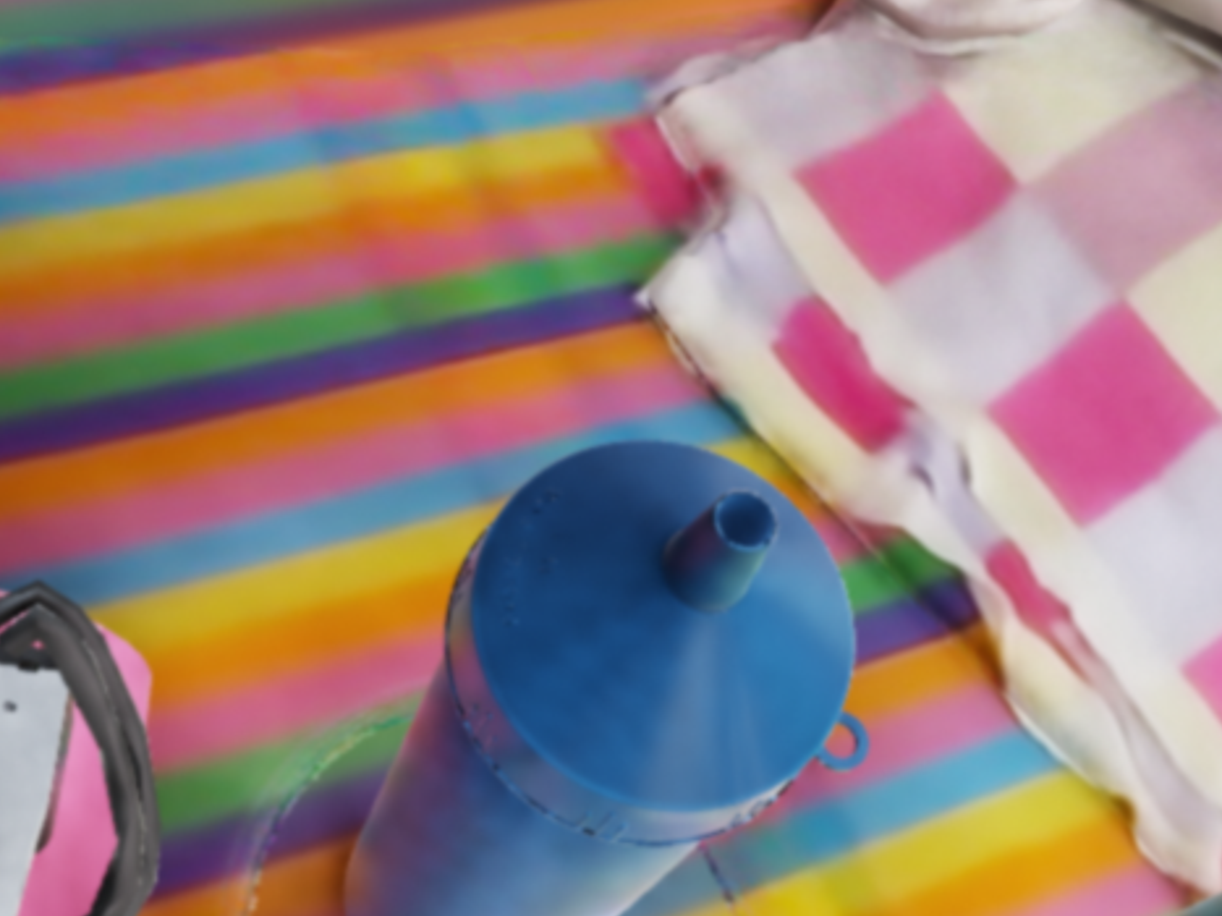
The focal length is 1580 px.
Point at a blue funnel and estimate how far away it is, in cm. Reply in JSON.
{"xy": [702, 587], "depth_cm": 29.1}
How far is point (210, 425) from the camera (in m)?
0.57
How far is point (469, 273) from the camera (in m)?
0.64
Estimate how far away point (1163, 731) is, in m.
0.58
